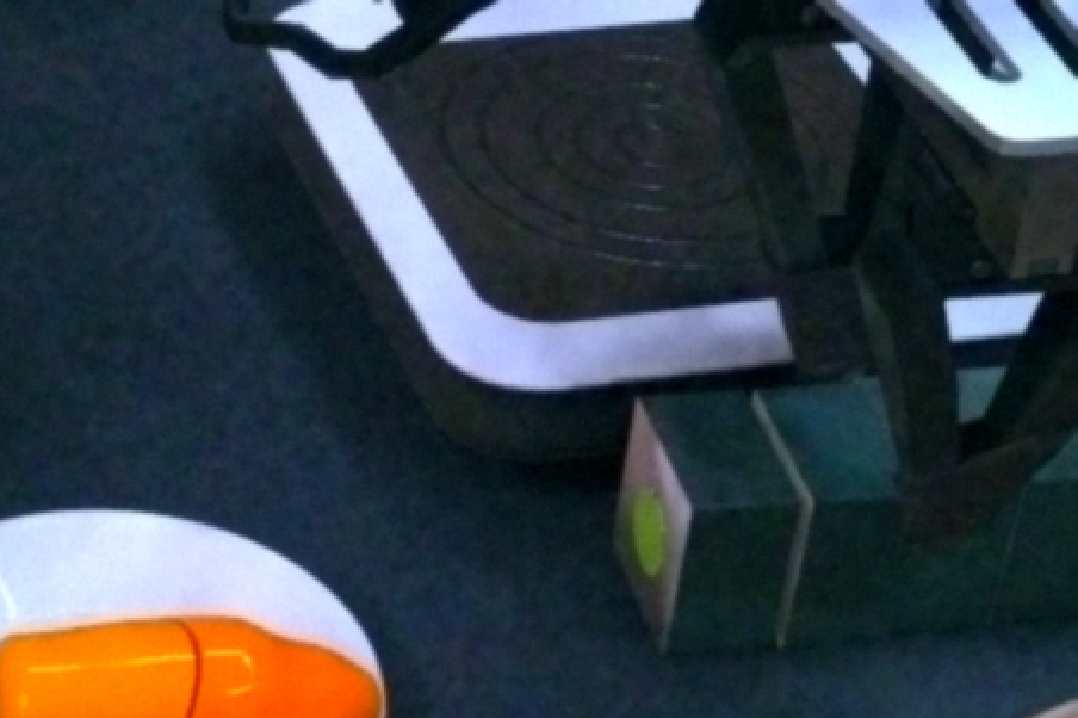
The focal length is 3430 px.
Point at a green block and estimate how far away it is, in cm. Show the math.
Position in the image: (688, 564)
Edge pixels: (698, 393), (715, 653)
Apparent size = √((715 − 698)² + (653 − 393)²) = 261 px
Physical size ≈ 5.0 cm
Distance = focal length × physical size / apparent size = 3430 × 5.0 / 261 = 65.7 cm
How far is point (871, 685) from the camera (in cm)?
65.8
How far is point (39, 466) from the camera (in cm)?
68.9
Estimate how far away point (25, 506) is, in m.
0.679
